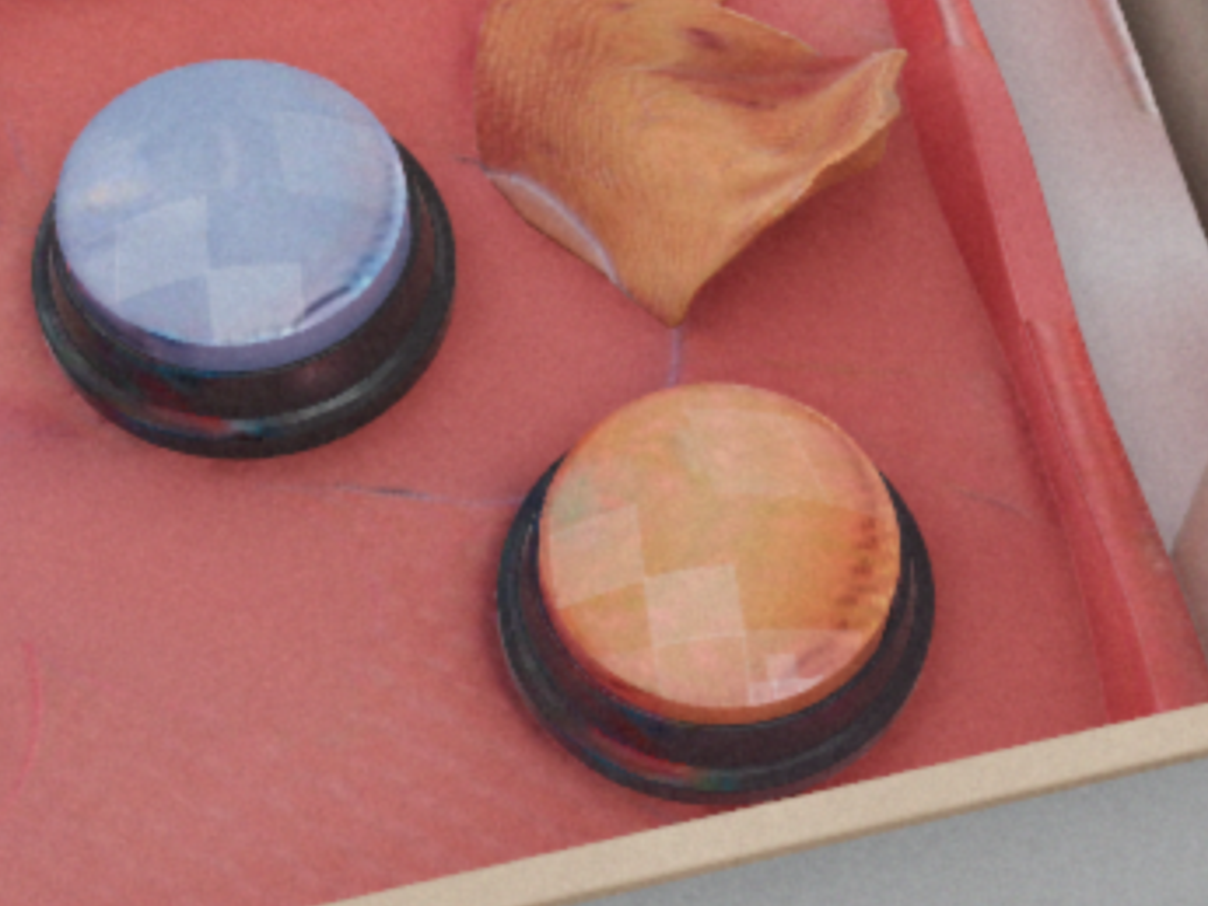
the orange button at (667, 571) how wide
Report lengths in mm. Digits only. 83
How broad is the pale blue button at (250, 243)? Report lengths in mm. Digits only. 84
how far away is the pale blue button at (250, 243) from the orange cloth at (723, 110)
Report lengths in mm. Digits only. 109
